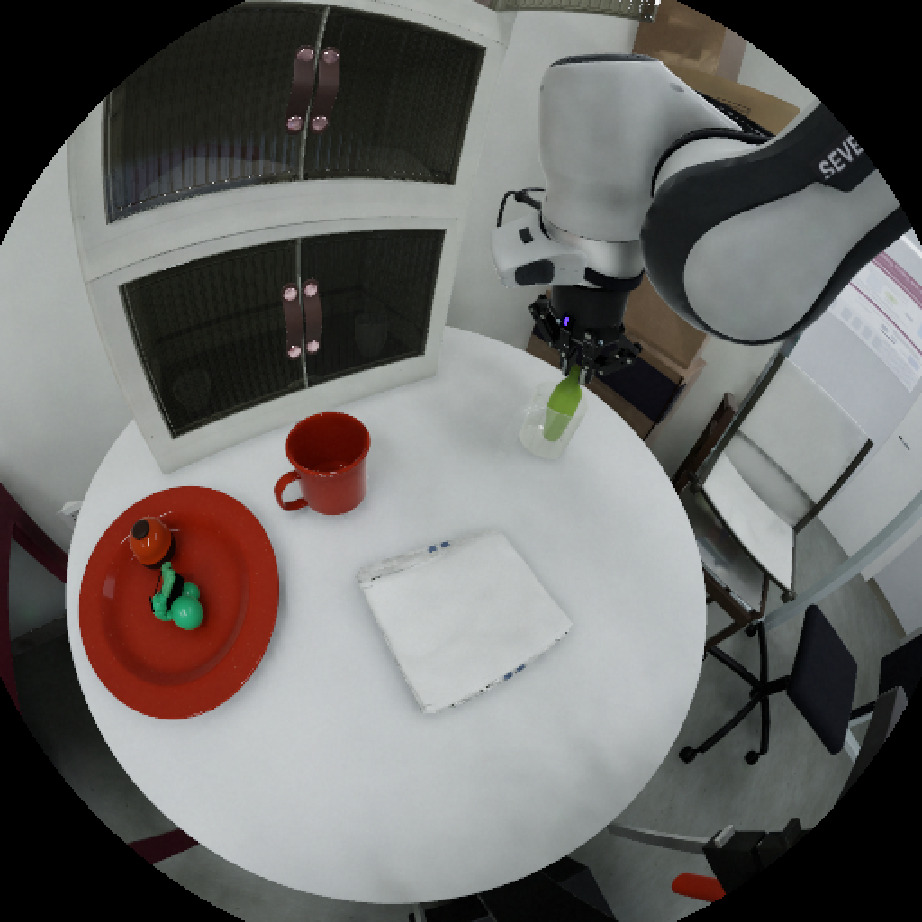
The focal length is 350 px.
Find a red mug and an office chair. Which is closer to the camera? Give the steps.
Red mug: pixel (344, 438), depth: about 38.3 cm
Office chair: pixel (816, 631), depth: about 63.1 cm
Depths: 38.3 < 63.1
Closer: red mug
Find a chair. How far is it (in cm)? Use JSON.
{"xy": [809, 461], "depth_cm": 72.1}
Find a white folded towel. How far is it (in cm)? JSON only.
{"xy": [449, 618], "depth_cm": 30.1}
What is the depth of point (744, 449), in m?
0.931
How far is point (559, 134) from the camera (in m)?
0.137
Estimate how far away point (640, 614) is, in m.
0.348
